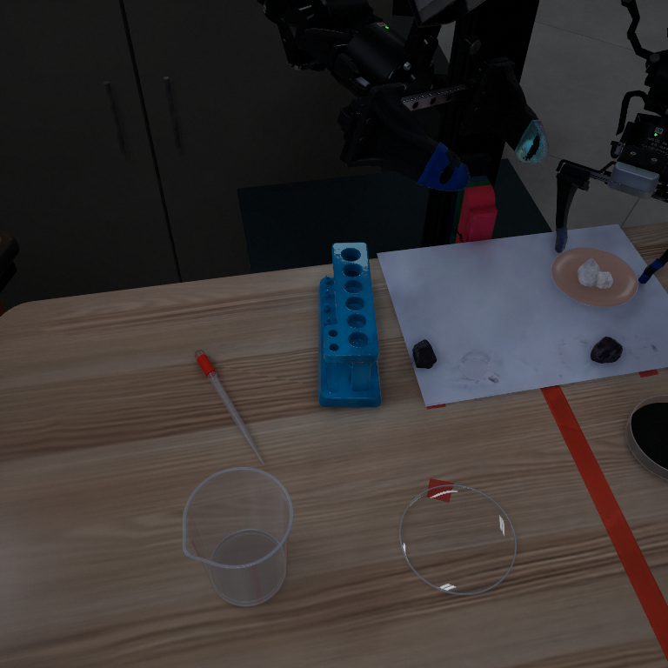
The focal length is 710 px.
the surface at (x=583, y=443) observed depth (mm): 653
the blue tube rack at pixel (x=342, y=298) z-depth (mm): 672
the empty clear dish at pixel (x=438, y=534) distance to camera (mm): 586
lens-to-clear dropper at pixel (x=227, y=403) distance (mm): 667
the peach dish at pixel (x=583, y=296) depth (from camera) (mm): 757
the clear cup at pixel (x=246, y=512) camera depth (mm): 568
